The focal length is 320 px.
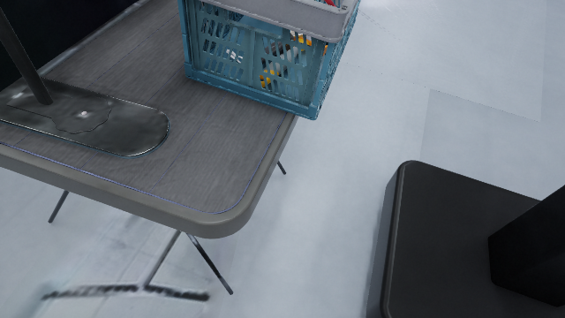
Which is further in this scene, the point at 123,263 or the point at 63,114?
the point at 123,263

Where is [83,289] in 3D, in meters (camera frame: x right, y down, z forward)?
(-0.573, 0.375, 0.924)

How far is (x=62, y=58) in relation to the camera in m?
0.45

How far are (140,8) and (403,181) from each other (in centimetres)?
86.1

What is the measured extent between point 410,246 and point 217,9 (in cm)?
77.6

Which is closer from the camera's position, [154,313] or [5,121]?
[5,121]

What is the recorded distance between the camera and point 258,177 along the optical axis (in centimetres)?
36.3

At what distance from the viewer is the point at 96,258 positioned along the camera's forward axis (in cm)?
98.1

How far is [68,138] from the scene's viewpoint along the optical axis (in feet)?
1.18

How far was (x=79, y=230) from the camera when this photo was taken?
102.6 centimetres

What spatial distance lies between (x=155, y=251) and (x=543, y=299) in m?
1.09

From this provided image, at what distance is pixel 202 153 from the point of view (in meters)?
0.38

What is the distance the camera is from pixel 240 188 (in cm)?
35.1

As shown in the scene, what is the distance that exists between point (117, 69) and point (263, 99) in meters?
0.21

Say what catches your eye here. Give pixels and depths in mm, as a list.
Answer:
- basket (207, 58): 476 mm

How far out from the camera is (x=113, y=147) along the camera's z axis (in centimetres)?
35.8

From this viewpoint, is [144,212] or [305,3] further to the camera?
[144,212]

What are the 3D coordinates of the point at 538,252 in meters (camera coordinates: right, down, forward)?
(0.583, 0.212, 0.729)
